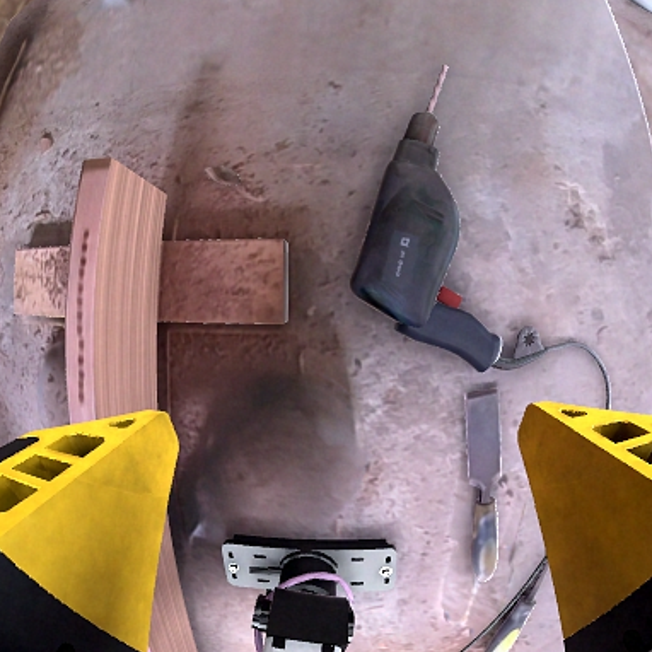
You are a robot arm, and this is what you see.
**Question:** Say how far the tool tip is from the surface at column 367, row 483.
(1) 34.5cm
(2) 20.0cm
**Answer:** (1)

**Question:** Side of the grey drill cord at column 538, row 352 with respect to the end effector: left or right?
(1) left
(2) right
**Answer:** (2)

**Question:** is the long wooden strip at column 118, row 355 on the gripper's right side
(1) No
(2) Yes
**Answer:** (1)

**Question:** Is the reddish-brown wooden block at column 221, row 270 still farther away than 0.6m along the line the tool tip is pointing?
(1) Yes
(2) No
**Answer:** (2)

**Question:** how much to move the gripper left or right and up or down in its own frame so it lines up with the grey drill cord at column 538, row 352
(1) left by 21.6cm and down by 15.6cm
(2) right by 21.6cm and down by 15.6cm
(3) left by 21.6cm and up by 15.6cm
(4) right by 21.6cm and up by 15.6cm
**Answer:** (2)

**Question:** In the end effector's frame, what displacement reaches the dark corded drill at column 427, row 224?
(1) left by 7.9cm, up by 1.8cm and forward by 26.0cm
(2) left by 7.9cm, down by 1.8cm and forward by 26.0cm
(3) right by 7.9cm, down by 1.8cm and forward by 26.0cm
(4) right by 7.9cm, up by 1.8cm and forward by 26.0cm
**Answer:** (3)

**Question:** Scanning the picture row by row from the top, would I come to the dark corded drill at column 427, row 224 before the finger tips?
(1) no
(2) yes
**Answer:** (2)

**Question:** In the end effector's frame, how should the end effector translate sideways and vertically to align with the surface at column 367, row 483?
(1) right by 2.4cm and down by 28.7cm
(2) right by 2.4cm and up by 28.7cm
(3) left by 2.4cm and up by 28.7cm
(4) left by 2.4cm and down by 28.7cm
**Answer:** (1)

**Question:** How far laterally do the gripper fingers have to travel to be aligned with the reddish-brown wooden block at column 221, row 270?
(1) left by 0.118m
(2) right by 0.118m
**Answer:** (1)

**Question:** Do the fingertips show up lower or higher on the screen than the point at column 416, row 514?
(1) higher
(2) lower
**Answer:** (1)

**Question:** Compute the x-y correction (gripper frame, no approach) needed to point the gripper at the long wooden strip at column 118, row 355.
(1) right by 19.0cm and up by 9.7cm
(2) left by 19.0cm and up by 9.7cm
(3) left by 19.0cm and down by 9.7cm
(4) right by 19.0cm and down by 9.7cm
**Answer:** (3)

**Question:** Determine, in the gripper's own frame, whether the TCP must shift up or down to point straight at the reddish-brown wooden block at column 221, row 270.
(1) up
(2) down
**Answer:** (2)

